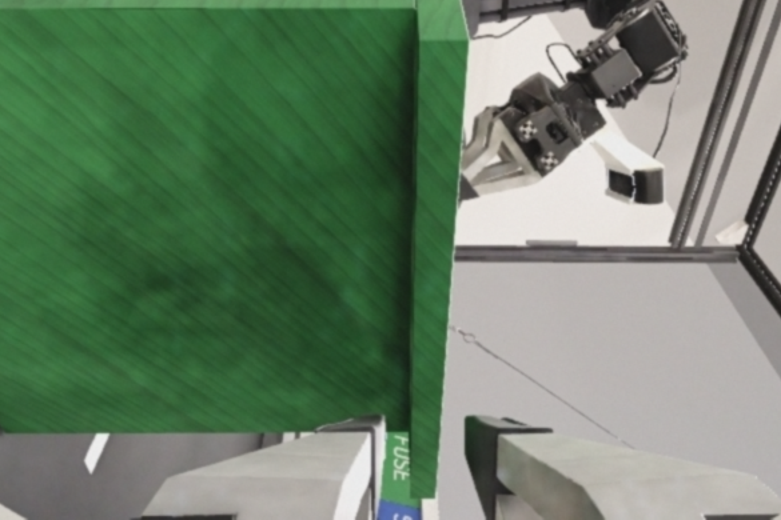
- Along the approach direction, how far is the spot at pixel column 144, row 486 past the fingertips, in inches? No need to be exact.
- About 4 in along the axis.
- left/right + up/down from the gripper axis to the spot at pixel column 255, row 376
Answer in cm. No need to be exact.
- The in-plane displacement from the gripper axis to the spot at pixel column 255, row 376 amounts to 4 cm to the left and 2 cm up.
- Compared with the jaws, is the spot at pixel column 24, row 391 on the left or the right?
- The answer is left.
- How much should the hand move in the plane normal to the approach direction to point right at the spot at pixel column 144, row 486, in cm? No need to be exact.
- Go 12 cm to the left and 8 cm down.
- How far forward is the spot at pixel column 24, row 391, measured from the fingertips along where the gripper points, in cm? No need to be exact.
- 1 cm in the pointing direction.
